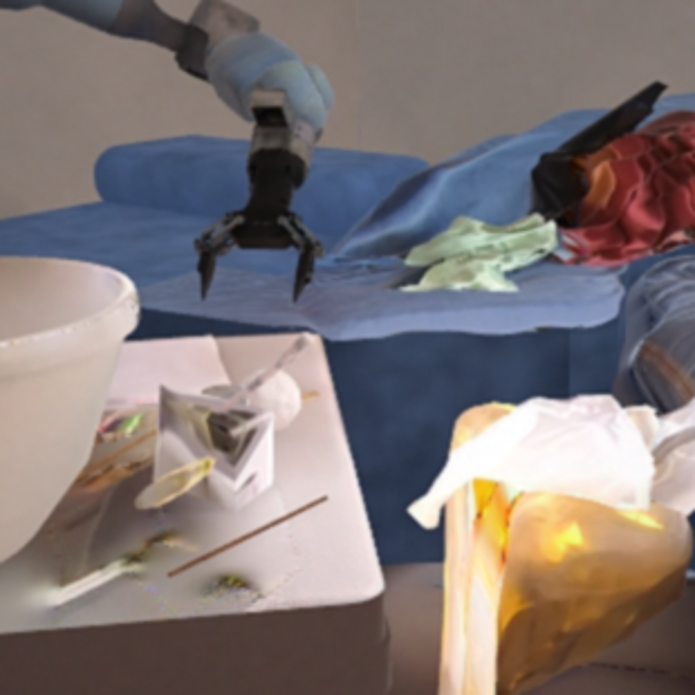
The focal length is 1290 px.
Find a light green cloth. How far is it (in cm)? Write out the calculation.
Pixel: (489, 252)
Opposite edges: (410, 252), (548, 252)
Span in pixels = 548 - 410 = 138 px
True span ≈ 25.9 cm
Depth = focal length · true span / span in pixels = 1290 · 25.9 / 138 = 242.1 cm
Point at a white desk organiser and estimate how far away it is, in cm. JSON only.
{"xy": [236, 467], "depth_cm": 115.7}
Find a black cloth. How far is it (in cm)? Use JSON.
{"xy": [548, 182], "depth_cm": 244.7}
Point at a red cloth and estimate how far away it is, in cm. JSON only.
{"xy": [655, 207], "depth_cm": 233.6}
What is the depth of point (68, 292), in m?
1.272
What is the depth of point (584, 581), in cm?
162.2
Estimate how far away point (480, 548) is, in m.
1.318
